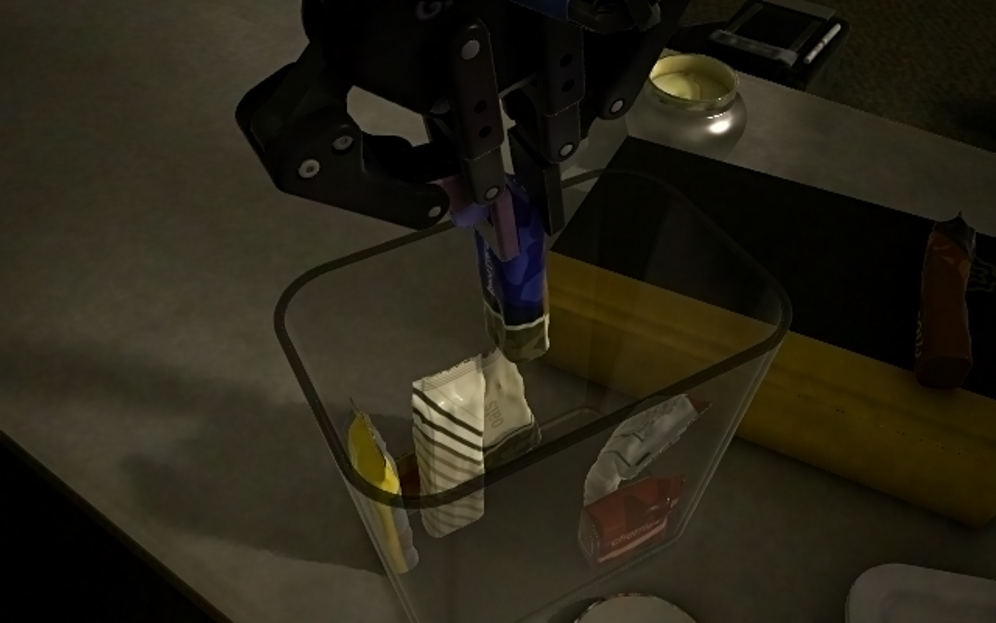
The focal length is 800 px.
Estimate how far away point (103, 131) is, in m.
0.601
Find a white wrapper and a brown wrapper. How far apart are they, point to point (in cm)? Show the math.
White wrapper: at (439, 466), depth ≈ 33.8 cm
Brown wrapper: at (950, 335), depth ≈ 36.2 cm
Gap in the image plane ≈ 23.4 cm
Depth gap = 36.2 − 33.8 = 2.4 cm
Total distance = √(gap in the image plane² + depth gap²) = √(23.4² + 2.4²) = 23.5 cm
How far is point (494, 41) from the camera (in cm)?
19.3
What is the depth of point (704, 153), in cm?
53.3
